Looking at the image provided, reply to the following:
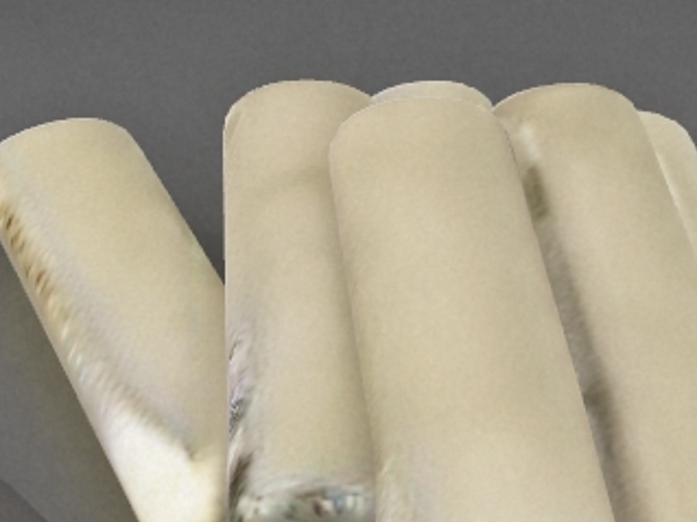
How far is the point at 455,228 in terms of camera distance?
0.19m

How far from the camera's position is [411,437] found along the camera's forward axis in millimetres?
166

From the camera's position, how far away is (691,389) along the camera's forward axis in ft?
0.58

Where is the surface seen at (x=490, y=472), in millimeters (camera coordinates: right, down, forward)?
(12, 18, 160)

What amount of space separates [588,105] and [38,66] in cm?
9.7

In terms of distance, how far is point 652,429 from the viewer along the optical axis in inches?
6.80

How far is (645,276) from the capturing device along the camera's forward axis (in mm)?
190

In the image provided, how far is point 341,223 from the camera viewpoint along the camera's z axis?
0.650 ft

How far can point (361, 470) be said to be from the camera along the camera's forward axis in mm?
168

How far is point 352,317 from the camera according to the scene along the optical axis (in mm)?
187

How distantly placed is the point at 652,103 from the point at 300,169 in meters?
0.08

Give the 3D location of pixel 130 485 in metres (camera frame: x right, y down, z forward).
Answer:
(-0.023, 0.024, 0.196)

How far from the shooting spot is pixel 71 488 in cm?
20.9

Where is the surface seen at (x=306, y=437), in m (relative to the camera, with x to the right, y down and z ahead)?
(-0.004, 0.016, 0.171)
